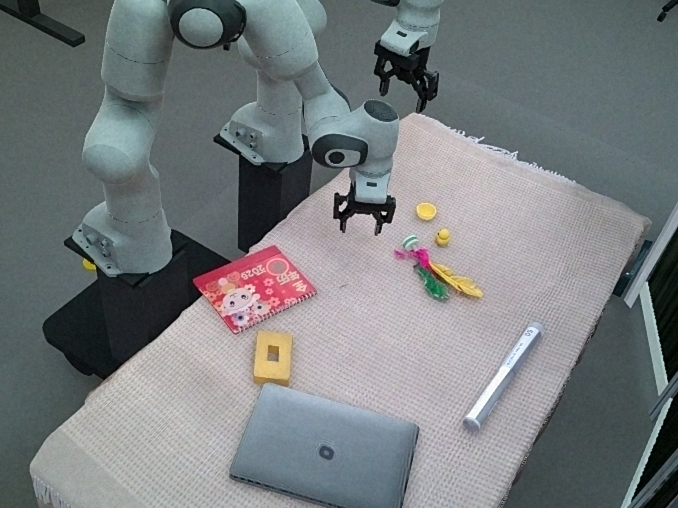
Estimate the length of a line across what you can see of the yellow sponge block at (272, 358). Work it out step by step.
Physical size: about 7.1 cm
Endpoints: (255, 357), (290, 360)
Size in the image = sqrt((290 - 255)^2 + (360 - 357)^2) = 35 px
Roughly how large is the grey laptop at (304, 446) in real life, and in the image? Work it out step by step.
Physical size: about 31.4 cm
Endpoints: (245, 430), (408, 476)
Size in the image = sqrt((408 - 245)^2 + (476 - 430)^2) = 169 px
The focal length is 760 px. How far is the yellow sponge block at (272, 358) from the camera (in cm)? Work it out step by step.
Depth = focal length * physical size / size in the image = 760 * 7.1 / 35 = 154.2 cm
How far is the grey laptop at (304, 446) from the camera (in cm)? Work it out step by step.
Depth = focal length * physical size / size in the image = 760 * 31.4 / 169 = 141.2 cm
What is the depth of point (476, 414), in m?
1.487
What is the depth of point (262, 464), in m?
1.377
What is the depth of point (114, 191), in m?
1.487
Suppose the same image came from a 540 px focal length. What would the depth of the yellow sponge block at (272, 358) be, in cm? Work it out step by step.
Depth = focal length * physical size / size in the image = 540 * 7.1 / 35 = 109.5 cm
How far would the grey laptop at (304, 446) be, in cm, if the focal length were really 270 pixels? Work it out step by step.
Depth = focal length * physical size / size in the image = 270 * 31.4 / 169 = 50.2 cm
